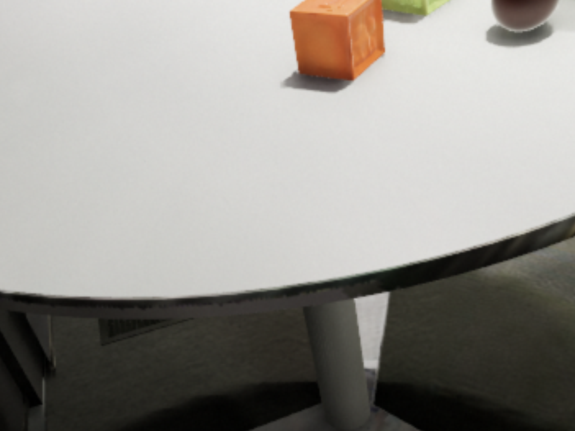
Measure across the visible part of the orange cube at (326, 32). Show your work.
Real span ≈ 7.7 cm
Edges: (292, 32), (383, 32)
Apparent span = 383 - 292 = 91 px
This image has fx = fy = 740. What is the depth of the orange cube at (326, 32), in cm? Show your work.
Distance from the camera = focal length * real span / apparent span = 740 * 7.7 / 91 = 62.6 cm
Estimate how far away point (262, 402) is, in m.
1.33
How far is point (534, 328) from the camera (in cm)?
134.9
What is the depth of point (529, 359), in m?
1.30
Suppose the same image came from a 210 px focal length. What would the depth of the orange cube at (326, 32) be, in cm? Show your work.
Distance from the camera = focal length * real span / apparent span = 210 * 7.7 / 91 = 17.8 cm
